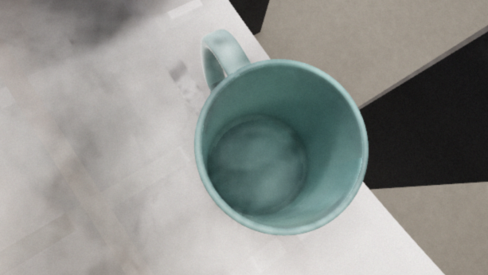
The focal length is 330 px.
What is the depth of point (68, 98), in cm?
21.8
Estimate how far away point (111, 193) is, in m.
0.211
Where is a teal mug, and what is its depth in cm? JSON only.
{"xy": [293, 145], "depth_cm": 24.0}
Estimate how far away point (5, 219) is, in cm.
19.6
